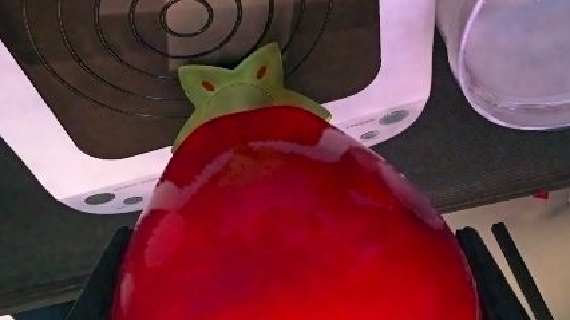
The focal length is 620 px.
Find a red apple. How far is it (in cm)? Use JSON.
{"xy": [261, 319], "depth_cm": 7.1}
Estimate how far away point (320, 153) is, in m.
0.087
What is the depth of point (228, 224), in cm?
7.8
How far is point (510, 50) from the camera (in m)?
0.255
